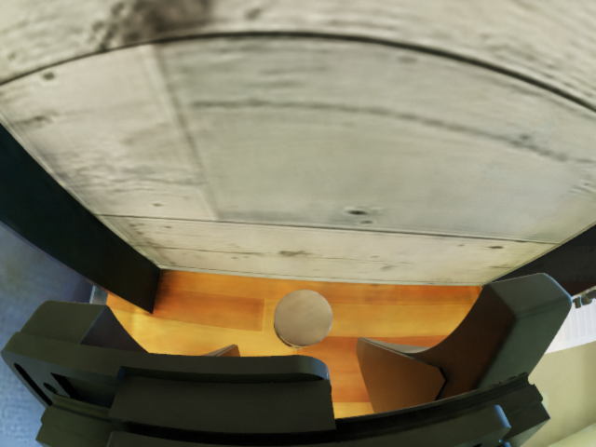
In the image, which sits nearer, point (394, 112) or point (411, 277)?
point (394, 112)

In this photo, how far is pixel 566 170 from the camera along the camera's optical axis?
9.0 cm

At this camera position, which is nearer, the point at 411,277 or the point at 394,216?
the point at 394,216

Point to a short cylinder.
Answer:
(300, 314)

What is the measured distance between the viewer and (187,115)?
0.087 metres

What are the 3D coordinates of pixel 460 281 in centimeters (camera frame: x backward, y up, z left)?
(-25.4, -5.6, -15.5)

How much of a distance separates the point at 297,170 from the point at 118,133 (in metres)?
0.070

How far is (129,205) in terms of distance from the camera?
0.147 meters

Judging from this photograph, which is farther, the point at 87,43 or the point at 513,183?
the point at 513,183

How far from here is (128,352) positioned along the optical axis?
36 mm

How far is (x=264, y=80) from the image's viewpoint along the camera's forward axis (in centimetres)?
7.4

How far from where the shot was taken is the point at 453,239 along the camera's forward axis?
165 mm

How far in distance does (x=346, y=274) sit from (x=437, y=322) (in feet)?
0.348

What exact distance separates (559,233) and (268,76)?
7.76 inches

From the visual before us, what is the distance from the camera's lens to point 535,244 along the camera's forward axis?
0.162 metres

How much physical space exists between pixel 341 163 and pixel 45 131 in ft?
0.400

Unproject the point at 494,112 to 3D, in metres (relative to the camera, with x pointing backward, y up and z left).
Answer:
(-0.074, 0.034, -0.060)

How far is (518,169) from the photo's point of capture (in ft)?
0.318
